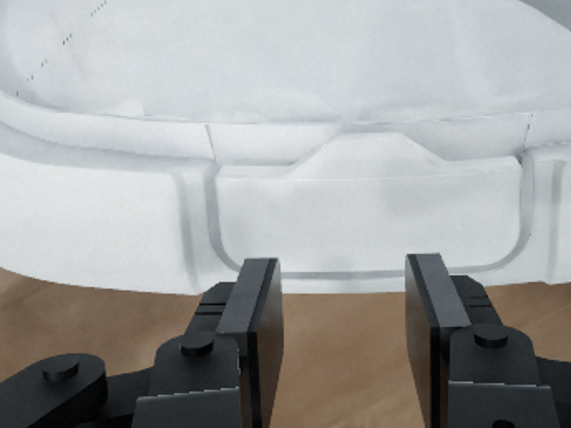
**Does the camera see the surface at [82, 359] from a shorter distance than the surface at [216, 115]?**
yes

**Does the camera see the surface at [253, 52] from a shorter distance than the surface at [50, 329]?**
yes

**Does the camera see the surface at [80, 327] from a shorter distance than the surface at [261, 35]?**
no

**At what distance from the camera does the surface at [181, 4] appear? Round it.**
25 centimetres.

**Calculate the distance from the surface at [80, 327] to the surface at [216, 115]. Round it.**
Estimated: 70 centimetres.

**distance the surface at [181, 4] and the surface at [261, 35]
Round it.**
Roughly 3 centimetres in a straight line.

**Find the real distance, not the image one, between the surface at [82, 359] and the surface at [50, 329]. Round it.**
Around 80 centimetres.

